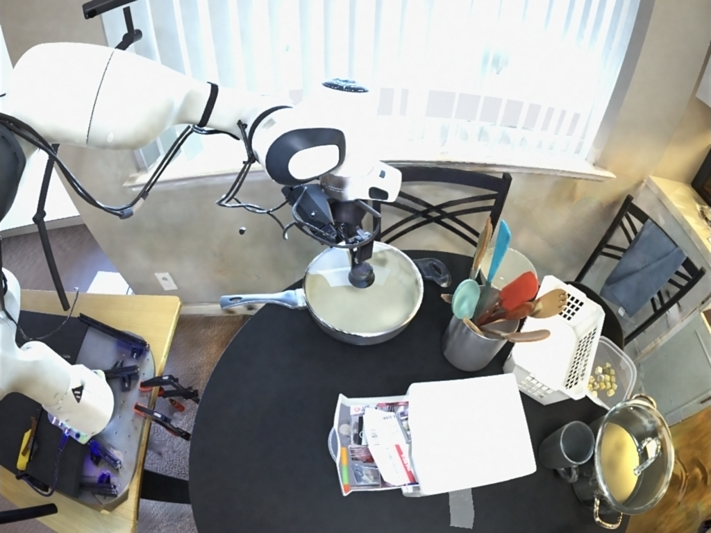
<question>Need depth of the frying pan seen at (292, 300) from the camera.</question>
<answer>722 mm.</answer>
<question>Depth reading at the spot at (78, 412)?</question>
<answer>459 mm.</answer>
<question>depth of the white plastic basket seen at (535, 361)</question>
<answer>689 mm.</answer>
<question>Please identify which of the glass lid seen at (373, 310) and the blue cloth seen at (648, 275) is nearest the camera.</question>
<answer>The glass lid.</answer>
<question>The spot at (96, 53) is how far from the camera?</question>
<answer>198 mm.</answer>
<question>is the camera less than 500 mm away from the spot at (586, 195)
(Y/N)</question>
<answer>N.</answer>
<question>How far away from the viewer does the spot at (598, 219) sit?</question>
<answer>1305 mm.</answer>
